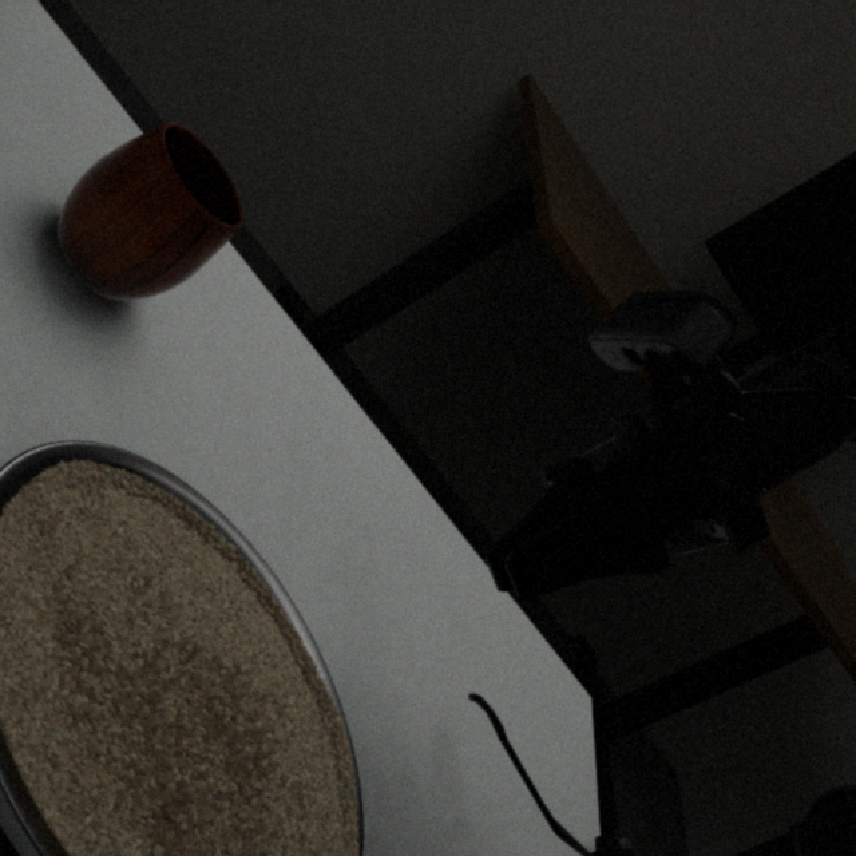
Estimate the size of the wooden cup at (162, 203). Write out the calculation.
Physical size ≈ 9.8 cm
Endpoints: (75, 270), (219, 161)
Size in the image = √((219 − 75)² + (270 − 161)²) = 181 px
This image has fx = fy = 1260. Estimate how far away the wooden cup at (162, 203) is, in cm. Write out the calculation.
Distance from the camera = focal length × physical size / size in the image = 1260 × 9.8 / 181 = 68.2 cm
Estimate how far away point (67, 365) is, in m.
0.62
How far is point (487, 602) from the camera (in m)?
0.94
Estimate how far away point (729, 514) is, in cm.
54.4
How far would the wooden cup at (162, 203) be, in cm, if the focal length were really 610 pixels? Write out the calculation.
Distance from the camera = focal length × physical size / size in the image = 610 × 9.8 / 181 = 33.0 cm
